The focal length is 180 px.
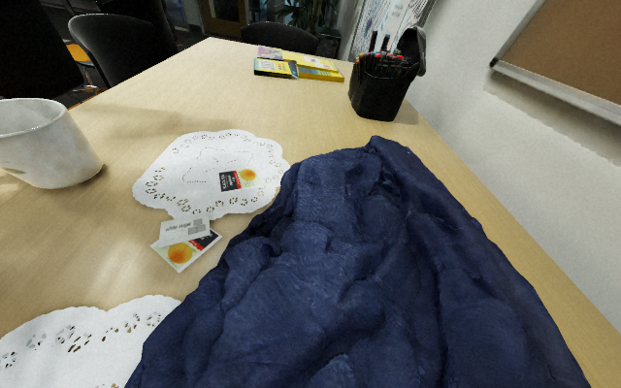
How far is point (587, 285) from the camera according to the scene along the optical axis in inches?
11.44

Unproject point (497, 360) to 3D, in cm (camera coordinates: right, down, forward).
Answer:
(14.8, 13.2, 14.2)

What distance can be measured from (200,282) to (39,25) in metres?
1.456

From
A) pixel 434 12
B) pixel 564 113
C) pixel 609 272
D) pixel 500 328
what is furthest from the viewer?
pixel 434 12

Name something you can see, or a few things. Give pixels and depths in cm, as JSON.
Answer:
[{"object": "white doily", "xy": [211, 189], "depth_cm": 28.9}, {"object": "yellow box", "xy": [288, 67], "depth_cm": 72.4}, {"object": "white cup", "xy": [55, 148], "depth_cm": 22.2}]

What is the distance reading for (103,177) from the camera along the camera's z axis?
0.910 feet

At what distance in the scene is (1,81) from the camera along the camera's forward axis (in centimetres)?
74.9

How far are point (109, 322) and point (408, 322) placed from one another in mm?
301

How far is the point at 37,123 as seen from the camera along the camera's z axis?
24.9cm

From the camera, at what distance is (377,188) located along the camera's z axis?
1.071 ft

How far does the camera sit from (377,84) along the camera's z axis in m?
0.494

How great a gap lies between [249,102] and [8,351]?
54.0 cm

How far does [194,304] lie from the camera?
16.9 cm

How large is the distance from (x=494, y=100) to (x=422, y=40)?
243mm

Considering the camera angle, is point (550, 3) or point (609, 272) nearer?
point (609, 272)

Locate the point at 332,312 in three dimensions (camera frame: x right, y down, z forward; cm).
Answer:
(2.2, 11.7, 17.7)

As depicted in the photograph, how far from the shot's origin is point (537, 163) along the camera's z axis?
0.363 m

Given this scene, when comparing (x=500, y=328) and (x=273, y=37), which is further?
(x=273, y=37)
